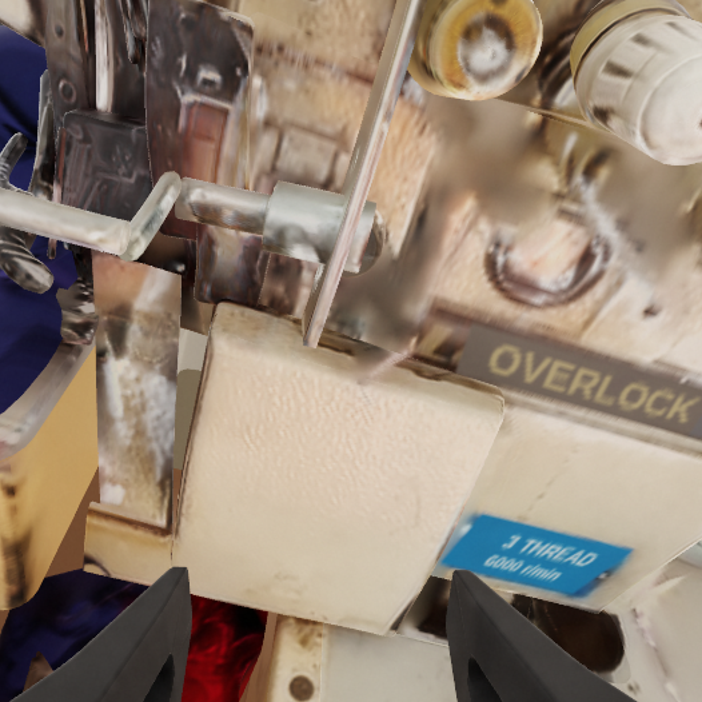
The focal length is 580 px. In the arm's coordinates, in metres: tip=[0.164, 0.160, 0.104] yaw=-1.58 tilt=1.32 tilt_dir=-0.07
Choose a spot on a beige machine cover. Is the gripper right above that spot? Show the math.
Beige machine cover: at (358, 425)
Going straight down, the gripper lands: below the picture
Gap right in the picture ~ 0.011 m
Gap up in the picture ~ 0.050 m
Picture right, in the arm's axes = (cos(yaw), sin(yaw)) = (cos(-1.58), sin(-1.58)) = (-0.009, -1.000)
Picture up, in the arm's axes = (-sin(yaw), cos(yaw)) = (1.000, -0.009)
Move = gap right * picture right + gap up * picture up = 0.011 * (-0.009, -1.000) + 0.050 * (1.000, -0.009) = (0.050, -0.011) m
New position = tip + move = (0.164, 0.160) + (0.050, -0.011) = (0.214, 0.149) m
Length of the move = sqrt(0.050**2 + (-0.011)**2) = 0.051 m
Lined up (within 0.02 m)? 0.051 >= 0.02, so no
